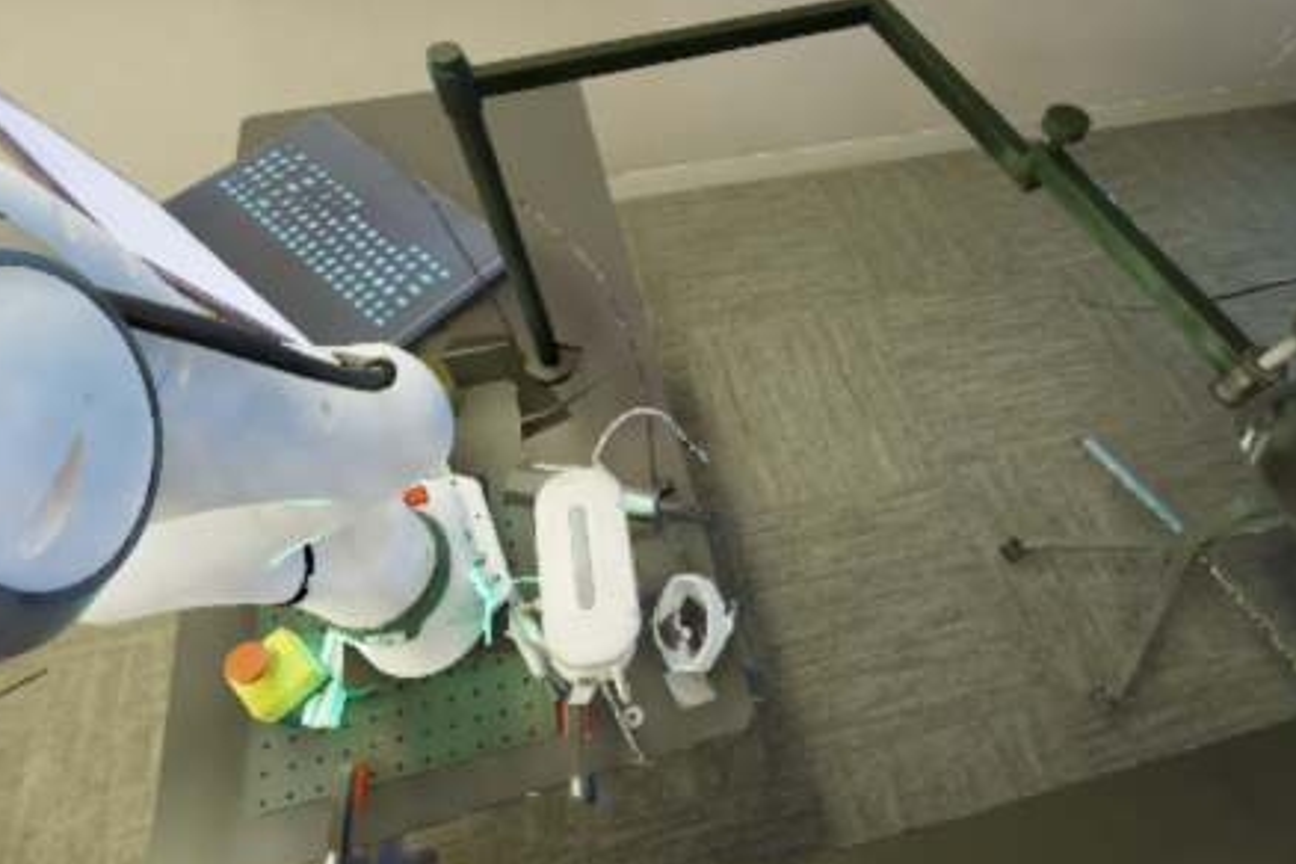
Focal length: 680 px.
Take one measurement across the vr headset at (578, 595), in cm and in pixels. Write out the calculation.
Actual size ~ 22.7 cm
Edge pixels: (563, 695), (599, 461)
Size in the image = sqrt((599 - 563)**2 + (695 - 461)**2) = 237 px
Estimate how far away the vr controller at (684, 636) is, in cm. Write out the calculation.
Actual size ~ 9.1 cm
Edge pixels: (669, 668), (711, 583)
Size in the image = sqrt((711 - 669)**2 + (668 - 583)**2) = 95 px
Depth = focal length * actual size / size in the image = 680 * 9.1 / 95 = 65.1 cm
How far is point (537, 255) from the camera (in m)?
1.062
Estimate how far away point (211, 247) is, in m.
1.010
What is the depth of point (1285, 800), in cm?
84.7
